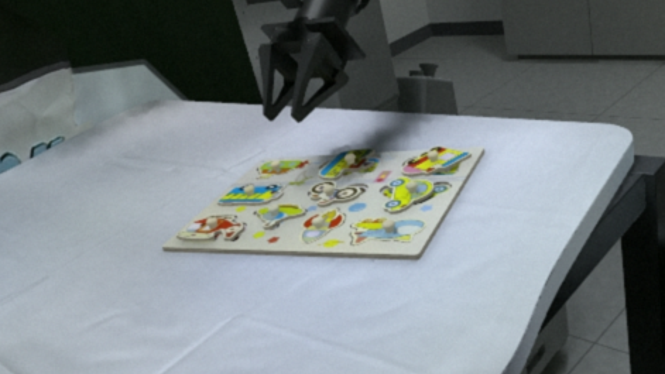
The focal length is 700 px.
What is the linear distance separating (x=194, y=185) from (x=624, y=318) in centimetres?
112.2

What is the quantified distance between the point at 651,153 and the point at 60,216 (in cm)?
194.1

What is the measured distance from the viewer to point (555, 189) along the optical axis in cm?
65.7

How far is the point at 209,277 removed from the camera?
2.205 ft

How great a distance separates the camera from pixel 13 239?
35.29 inches

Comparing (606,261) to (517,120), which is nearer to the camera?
(517,120)

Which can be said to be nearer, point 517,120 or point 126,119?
point 517,120

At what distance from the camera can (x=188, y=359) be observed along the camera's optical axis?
556 millimetres

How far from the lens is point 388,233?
64.8 centimetres

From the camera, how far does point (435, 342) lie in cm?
49.8

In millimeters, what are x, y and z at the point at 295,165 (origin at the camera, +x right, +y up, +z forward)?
(-45, 26, 863)

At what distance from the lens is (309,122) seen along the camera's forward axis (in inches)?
40.35

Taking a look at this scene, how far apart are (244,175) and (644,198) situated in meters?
0.460

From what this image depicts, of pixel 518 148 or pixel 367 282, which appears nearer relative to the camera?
pixel 367 282

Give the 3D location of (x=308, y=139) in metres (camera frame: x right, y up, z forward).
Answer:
(-0.033, 0.065, 0.960)

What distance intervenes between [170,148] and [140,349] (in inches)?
21.05

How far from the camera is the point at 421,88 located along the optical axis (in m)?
1.353
